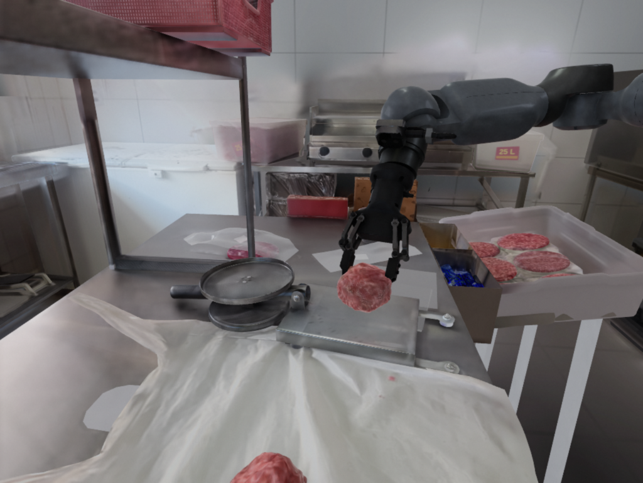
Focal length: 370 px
[INFO] farther item, the spot at (x=419, y=347) vs the spot at (x=30, y=417): The spot at (x=419, y=347)
[INFO] the spot at (x=229, y=409) z distance from camera: 17.5 in
[INFO] depth of the spot at (x=459, y=431): 16.6 in
[INFO] the raw red meat portion at (x=363, y=280) z-depth: 19.4 in
[INFO] depth reading for the spot at (x=464, y=91): 24.2 in
